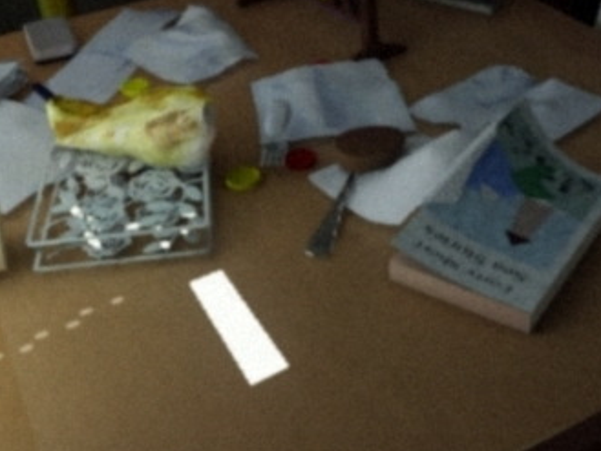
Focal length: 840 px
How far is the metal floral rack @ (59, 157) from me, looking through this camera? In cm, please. ~83.5 centimetres.
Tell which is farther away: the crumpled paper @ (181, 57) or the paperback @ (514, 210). The crumpled paper.
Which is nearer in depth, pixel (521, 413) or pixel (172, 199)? Pixel (521, 413).
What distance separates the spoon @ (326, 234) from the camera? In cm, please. ~74.3 centimetres.
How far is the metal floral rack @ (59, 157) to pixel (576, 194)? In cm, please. ~49.4 centimetres.
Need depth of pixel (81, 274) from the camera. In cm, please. ~73.2 centimetres.
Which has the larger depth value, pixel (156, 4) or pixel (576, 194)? Pixel (156, 4).
